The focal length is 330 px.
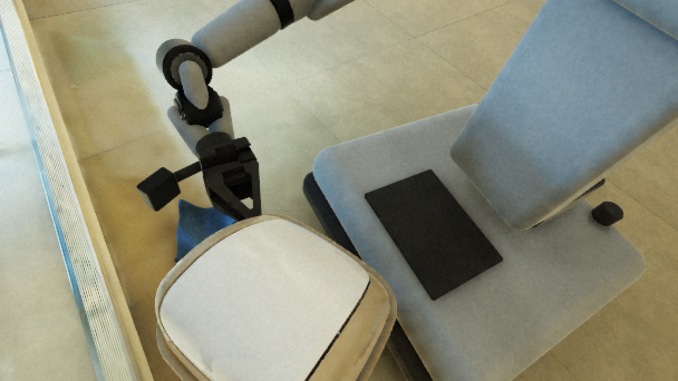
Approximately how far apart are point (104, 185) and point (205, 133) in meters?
0.401

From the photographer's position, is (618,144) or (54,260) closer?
(618,144)

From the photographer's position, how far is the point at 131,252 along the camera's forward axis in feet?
2.077

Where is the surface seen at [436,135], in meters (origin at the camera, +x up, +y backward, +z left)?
(0.113, -0.678, -0.200)

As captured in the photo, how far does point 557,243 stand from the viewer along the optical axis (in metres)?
0.570

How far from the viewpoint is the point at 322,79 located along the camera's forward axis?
1027 mm

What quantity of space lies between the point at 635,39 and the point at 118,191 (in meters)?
0.848

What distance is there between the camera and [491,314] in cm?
47.7

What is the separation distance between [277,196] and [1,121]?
1.823ft

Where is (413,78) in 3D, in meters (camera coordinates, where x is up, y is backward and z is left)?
(0.375, -1.108, -0.247)

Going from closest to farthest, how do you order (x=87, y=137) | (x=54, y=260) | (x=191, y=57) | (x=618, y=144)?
1. (x=618, y=144)
2. (x=191, y=57)
3. (x=54, y=260)
4. (x=87, y=137)

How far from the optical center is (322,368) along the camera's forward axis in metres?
0.239

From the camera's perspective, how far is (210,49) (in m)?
0.450

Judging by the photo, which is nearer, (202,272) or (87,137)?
(202,272)

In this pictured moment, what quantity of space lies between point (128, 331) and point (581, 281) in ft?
2.389

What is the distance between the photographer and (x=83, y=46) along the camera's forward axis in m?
0.938

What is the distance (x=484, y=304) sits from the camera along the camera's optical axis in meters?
0.484

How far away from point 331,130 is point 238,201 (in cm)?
53.9

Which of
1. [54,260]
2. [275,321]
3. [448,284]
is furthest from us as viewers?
[54,260]

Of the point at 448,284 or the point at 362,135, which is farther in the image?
the point at 362,135

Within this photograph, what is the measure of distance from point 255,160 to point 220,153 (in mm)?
45

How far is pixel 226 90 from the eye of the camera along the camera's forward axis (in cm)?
93.0

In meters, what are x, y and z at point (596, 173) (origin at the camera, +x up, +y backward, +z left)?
(0.019, -0.359, -0.278)
